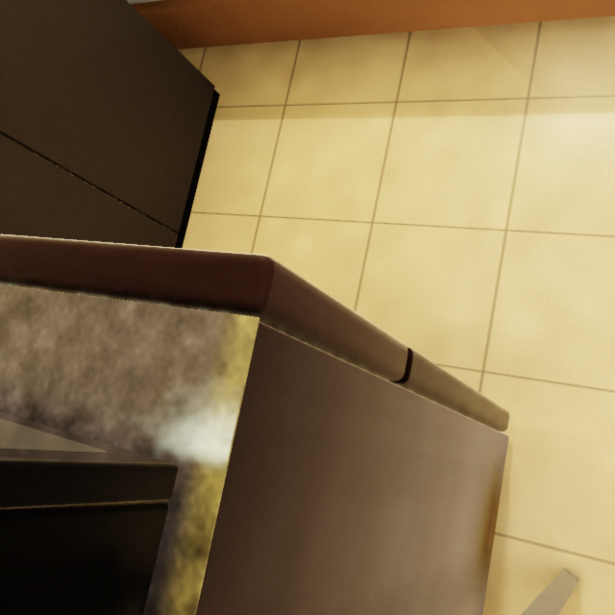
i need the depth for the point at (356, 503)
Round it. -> 3 ft
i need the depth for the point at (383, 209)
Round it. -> 7 ft
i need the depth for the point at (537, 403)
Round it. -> 6 ft
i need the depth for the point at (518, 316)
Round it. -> 6 ft
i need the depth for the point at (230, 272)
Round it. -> 2 ft
